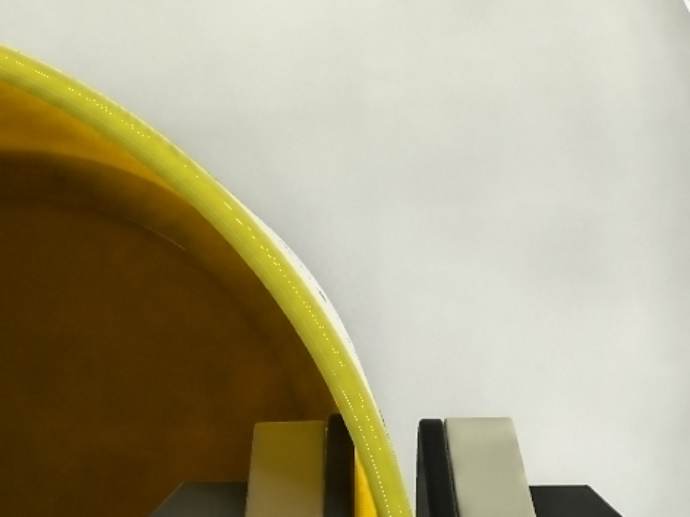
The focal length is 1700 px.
Input: Estimate depth: the surface at (69, 46). I need it in centimetres. Roughly is fine. Tell me briefly.
Output: About 20 centimeters.
Input: How far away does the surface at (334, 261) sit from the point where this was shot, in centimetres? Roughly is fine. Tell me briefly.
Output: Around 20 centimeters.
Input: Along the viewing direction, how far away is the surface at (372, 69), in centimetres? Roughly is fine. Tell me briefly.
Output: About 20 centimeters.
Input: Depth of the surface at (144, 488) from the viewer, in centimetres? Roughly is fine. Tell me briefly.
Output: About 19 centimeters.
Input: What's the range from the camera to the surface at (204, 467), in centimetres? Roughly is fine. Tell me briefly.
Output: The depth is 19 centimeters.
Input: I need the actual distance from the surface at (69, 46) to the surface at (374, 320), not the on-screen one. I need it in centimetres. Roughly is fine. Tell me briefly.
Output: My estimate is 5 centimeters.
Input: Length of the straight line joining the surface at (144, 488) and the surface at (334, 261), in centimetres? Roughly is fine. Tell me briefly.
Output: ~3 centimeters
